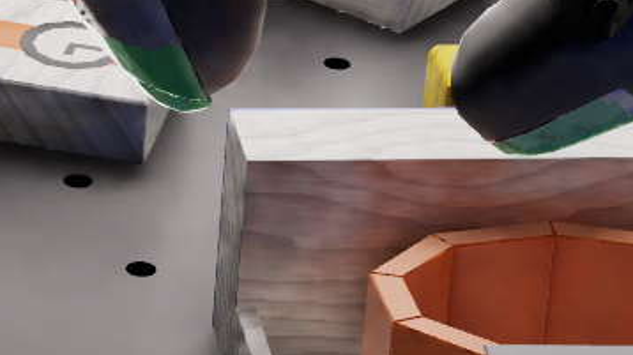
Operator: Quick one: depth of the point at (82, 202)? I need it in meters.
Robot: Its depth is about 0.581 m.
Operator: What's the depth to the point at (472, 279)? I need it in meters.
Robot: Estimated at 0.523 m.
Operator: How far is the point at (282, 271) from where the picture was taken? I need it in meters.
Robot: Estimated at 0.526 m.
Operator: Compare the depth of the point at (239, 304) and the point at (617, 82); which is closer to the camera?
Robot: The nearer one is the point at (617, 82).
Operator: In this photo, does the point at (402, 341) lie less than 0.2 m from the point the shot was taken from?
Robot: No
